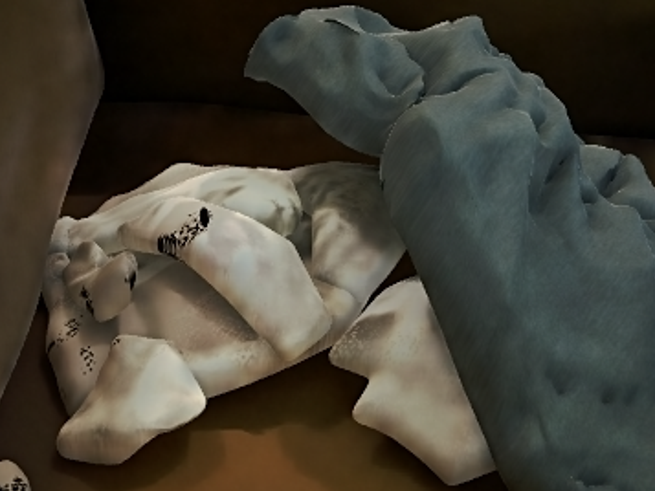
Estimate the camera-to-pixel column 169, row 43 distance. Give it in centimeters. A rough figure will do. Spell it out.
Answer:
Fifty-eight centimetres.
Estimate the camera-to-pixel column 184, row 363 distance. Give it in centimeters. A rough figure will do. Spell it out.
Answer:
Thirty-nine centimetres.
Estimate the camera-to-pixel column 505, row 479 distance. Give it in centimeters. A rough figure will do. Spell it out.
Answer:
Thirty-five centimetres.
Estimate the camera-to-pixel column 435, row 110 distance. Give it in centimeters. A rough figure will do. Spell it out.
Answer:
Thirty-six centimetres.
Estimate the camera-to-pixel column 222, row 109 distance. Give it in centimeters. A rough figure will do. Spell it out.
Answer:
Sixty-one centimetres.
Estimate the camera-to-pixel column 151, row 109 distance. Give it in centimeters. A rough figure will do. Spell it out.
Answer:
Sixty centimetres.
